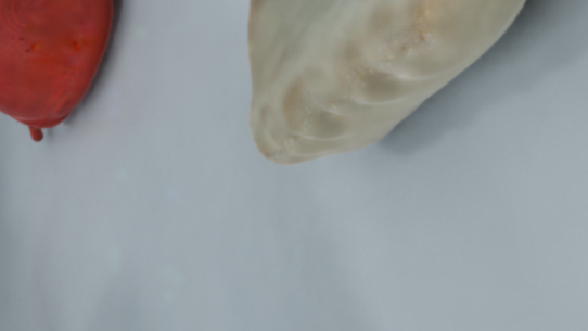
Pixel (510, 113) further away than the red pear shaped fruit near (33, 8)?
no
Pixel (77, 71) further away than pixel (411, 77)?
yes
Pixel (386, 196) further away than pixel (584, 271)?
yes
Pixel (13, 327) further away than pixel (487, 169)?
yes
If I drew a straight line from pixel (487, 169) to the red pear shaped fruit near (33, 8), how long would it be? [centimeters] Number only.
28.4
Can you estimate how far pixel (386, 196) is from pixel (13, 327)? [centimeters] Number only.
34.9
